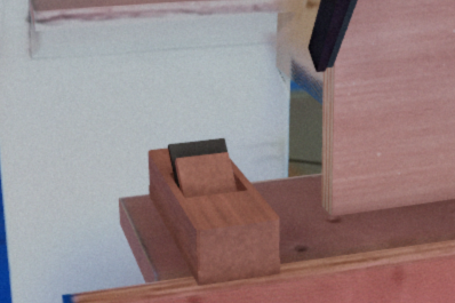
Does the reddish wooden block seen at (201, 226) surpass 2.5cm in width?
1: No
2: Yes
2
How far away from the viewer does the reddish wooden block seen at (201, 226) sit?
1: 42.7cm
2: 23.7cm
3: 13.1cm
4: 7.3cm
1
